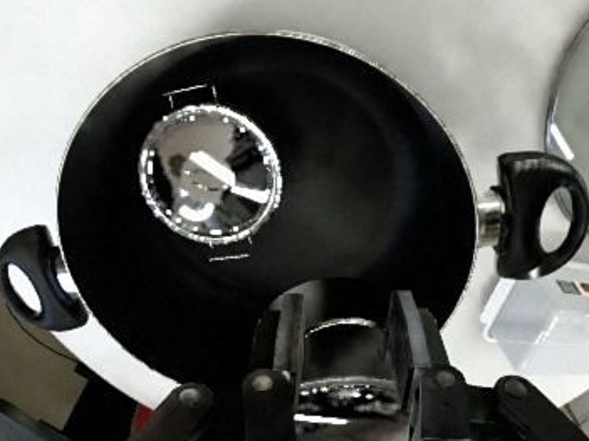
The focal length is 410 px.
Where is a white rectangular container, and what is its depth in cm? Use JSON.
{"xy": [504, 285], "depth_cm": 32.4}
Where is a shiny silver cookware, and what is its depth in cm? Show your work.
Position in the image: (225, 183)
Endpoints: (157, 121), (262, 226)
Size in the image = √((262 − 157)² + (226 − 121)²) = 148 px
Actual size ≈ 9.9 cm
Depth = focal length × actual size ÷ size in the image = 410 × 9.9 ÷ 148 = 27.4 cm
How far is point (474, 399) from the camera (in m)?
0.10
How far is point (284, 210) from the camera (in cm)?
31.3
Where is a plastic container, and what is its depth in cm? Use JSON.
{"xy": [541, 342], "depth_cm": 27.7}
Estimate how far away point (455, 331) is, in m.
0.37
